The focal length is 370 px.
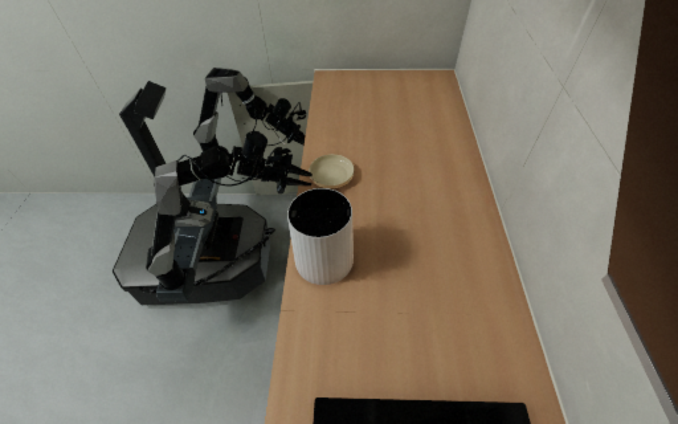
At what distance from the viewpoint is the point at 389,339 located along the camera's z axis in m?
0.832

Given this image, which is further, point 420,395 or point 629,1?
point 420,395

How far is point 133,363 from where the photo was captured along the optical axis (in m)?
1.581

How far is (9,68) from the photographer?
63.73 inches

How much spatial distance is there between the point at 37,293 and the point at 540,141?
223.5cm

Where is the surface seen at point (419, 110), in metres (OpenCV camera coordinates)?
(0.300, -0.380, 1.384)

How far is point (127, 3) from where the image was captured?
1400 mm

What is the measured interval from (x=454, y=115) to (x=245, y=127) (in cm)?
92.1

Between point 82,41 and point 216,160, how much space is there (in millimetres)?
1102

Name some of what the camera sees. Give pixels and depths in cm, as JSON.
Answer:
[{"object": "cream shallow dish", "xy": [340, 168], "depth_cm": 118.0}, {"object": "white fluted container", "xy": [309, 232], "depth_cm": 78.6}]

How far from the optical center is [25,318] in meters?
1.724

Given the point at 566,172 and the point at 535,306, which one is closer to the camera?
the point at 566,172

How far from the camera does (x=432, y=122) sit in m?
1.336

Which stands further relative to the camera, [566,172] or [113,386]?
[113,386]

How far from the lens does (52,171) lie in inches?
82.89

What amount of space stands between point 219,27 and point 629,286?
154.7 cm

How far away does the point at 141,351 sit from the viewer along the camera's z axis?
1.613 meters

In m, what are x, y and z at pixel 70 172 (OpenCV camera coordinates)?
(-1.533, -0.223, 2.110)
